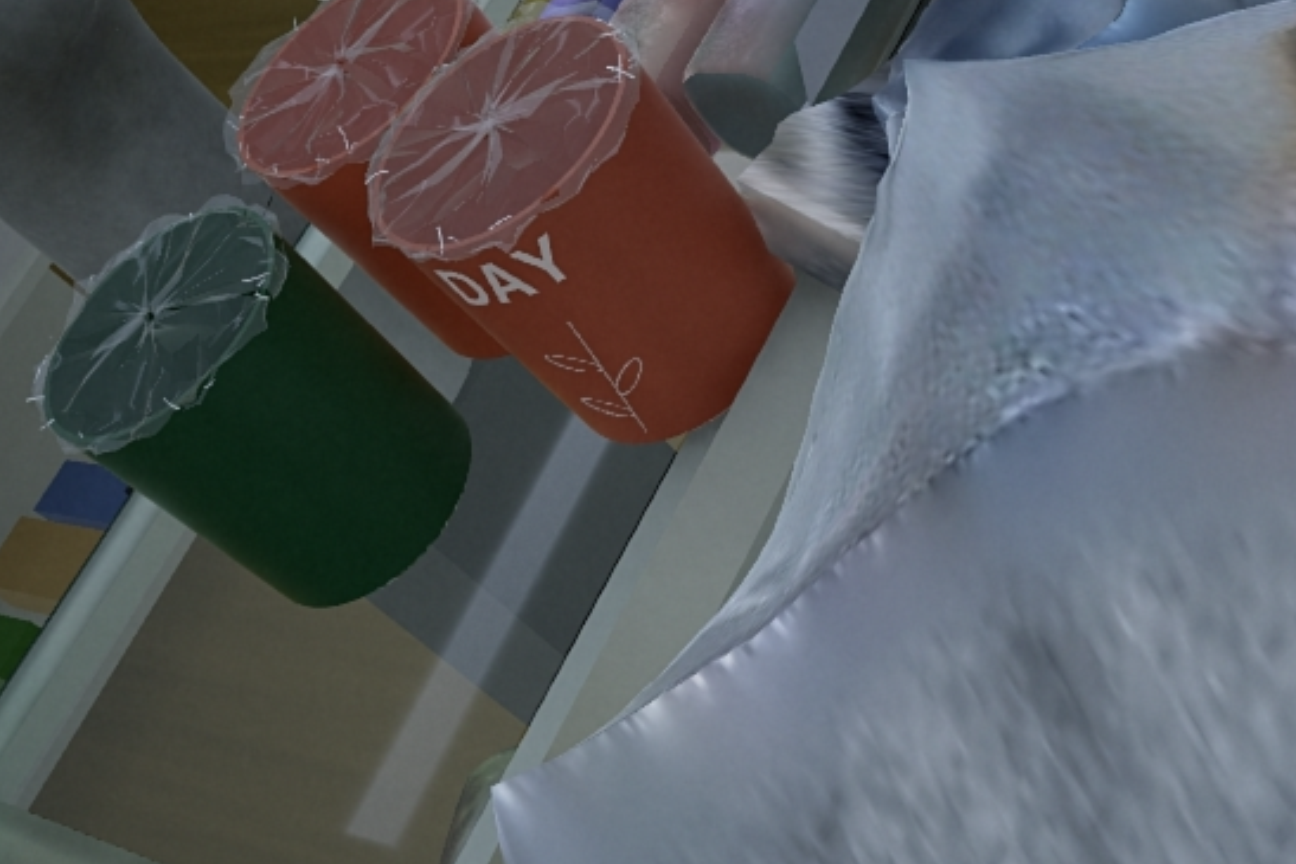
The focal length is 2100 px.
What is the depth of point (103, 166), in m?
0.938
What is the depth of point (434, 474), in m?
0.583
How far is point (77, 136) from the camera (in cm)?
91.8
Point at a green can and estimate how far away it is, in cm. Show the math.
Pixel: (273, 384)
Edges: (104, 264), (395, 577)
Size in the image = sqrt((395 - 104)^2 + (577 - 264)^2) = 427 px
Physical size: about 11.5 cm
Distance from the camera = focal length * physical size / size in the image = 2100 * 11.5 / 427 = 56.6 cm
